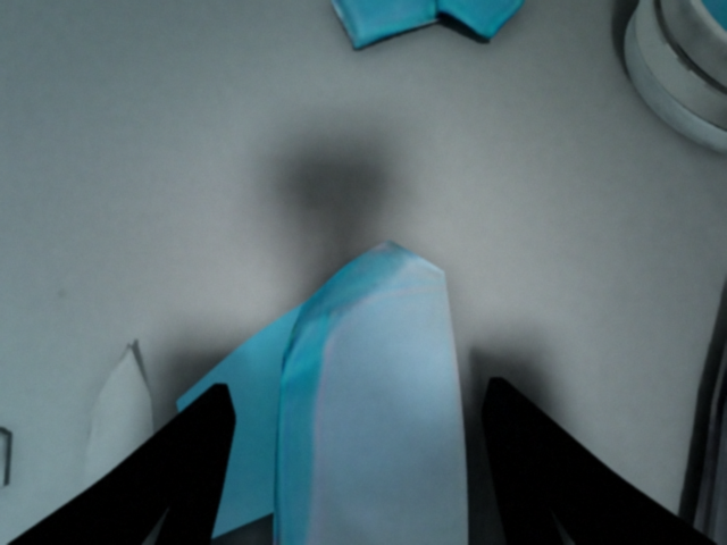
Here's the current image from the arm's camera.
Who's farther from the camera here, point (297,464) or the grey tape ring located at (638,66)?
the grey tape ring located at (638,66)

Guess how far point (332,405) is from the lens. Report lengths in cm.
9.9 cm

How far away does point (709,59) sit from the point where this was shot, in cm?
10.2 cm

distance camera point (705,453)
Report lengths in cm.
9.0 cm

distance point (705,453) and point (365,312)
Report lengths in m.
0.088 m

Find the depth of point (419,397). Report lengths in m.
0.098 m

